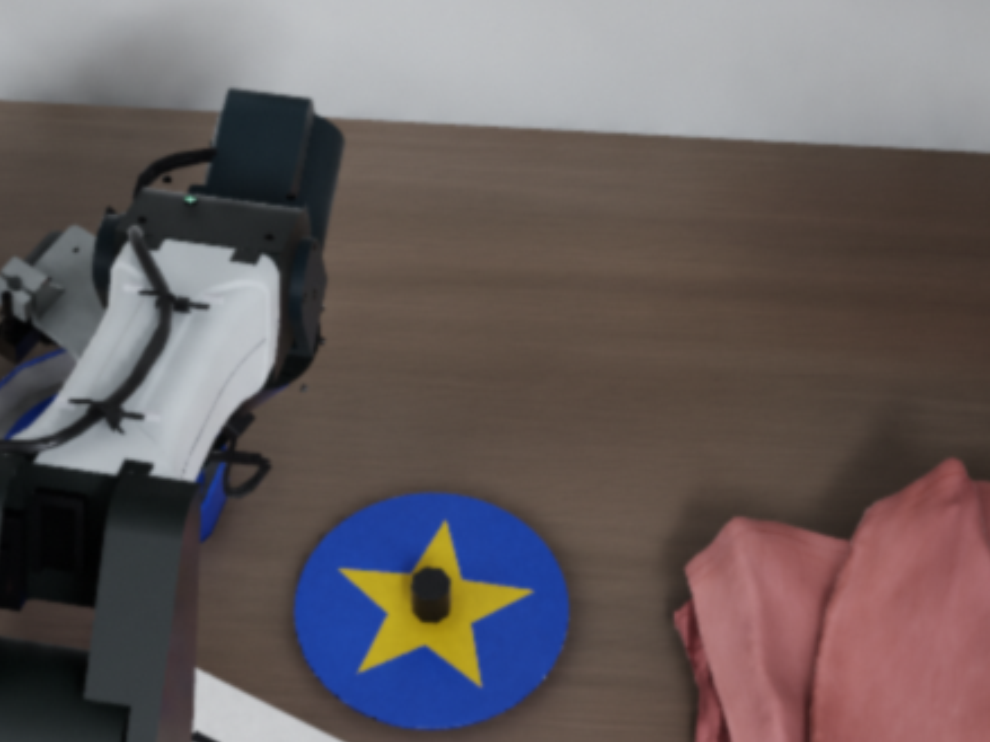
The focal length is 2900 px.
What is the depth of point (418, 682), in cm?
135.1
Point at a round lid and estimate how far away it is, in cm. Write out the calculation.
Position in the image: (485, 628)
Edge pixels: (295, 612), (568, 612)
Apparent size = 568 - 295 = 273 px
True size ≈ 12.9 cm
Distance = focal length · true size / apparent size = 2900 · 12.9 / 273 = 137.0 cm
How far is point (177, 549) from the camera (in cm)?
94.5
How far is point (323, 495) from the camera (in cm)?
141.9
